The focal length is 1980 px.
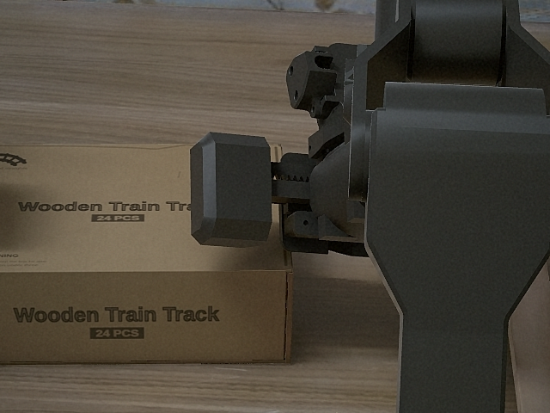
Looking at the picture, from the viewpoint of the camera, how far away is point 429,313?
2.383ft

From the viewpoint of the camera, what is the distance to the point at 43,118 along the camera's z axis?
56.25 inches

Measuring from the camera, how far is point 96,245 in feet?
3.82

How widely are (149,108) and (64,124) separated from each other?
6.4 centimetres

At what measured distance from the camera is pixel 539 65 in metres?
0.78

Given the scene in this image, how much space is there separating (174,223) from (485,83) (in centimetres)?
40.8

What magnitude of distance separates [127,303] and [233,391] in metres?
0.08

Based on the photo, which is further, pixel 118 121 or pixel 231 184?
pixel 118 121

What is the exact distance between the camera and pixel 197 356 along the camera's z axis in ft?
3.86

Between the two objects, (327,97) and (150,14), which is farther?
(150,14)

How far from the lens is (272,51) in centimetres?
152.6

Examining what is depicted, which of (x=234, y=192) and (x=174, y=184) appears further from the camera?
(x=174, y=184)

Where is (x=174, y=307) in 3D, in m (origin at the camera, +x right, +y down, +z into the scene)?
(-0.058, 0.059, 1.157)

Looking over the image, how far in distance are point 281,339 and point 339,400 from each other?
0.05 metres

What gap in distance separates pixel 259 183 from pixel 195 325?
102mm

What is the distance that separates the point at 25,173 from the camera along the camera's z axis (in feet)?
4.04

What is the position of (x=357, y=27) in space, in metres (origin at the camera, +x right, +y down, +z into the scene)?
(0.065, -0.141, 1.564)

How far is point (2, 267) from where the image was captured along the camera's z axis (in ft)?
3.75

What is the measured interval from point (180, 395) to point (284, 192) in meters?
0.14

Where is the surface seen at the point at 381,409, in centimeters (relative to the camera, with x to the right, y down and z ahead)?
(6.1, 11.7, 114.7)

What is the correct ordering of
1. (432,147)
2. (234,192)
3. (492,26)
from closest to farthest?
1. (432,147)
2. (492,26)
3. (234,192)

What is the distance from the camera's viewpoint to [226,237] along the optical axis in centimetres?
111.1

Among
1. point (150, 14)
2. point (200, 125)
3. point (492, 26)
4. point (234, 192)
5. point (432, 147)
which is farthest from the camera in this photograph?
point (150, 14)
